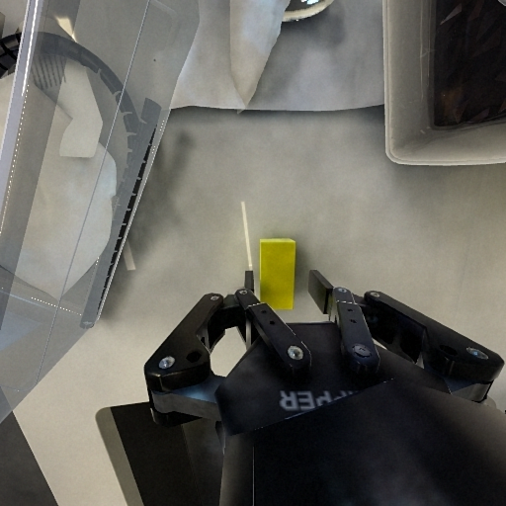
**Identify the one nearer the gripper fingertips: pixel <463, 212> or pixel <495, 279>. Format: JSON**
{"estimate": "pixel <463, 212>"}

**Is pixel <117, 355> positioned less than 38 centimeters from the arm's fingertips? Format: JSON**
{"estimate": true}

